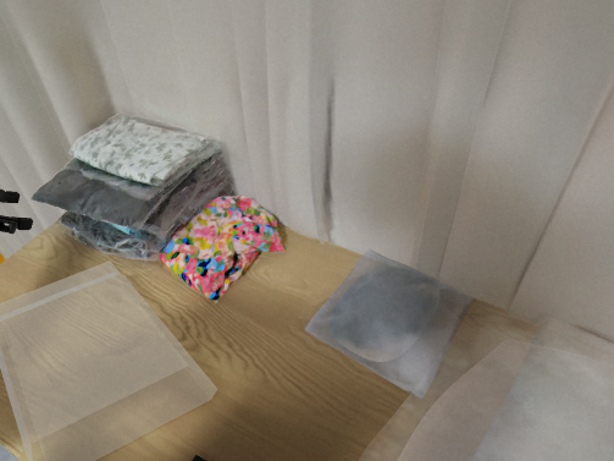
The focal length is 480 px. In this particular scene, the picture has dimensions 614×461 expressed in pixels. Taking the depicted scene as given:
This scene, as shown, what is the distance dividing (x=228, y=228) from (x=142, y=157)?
20.9 centimetres

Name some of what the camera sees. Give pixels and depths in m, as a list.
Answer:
- frosted bag [404,301]: 0.803 m
- clear plastic bag [99,352]: 0.748 m
- bagged white flowered garment [120,136]: 0.946 m

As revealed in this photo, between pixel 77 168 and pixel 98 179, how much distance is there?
3.05 inches

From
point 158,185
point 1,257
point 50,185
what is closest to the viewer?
point 158,185

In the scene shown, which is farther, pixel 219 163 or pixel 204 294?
pixel 219 163

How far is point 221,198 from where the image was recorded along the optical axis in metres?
0.97

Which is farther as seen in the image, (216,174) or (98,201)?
(216,174)

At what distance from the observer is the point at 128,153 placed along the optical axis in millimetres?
900

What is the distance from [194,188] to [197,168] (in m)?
0.04

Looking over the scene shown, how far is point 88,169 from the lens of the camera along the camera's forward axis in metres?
0.92

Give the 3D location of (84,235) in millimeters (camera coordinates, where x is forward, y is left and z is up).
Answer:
(939, 444, -10)

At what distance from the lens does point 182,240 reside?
915 millimetres

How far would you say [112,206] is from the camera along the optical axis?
842 millimetres

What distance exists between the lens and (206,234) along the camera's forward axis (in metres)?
0.93

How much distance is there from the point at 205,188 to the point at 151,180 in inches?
5.22

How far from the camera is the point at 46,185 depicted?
3.004ft

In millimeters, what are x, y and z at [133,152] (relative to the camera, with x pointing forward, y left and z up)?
(900, 331, 148)

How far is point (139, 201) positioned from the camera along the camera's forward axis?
836mm
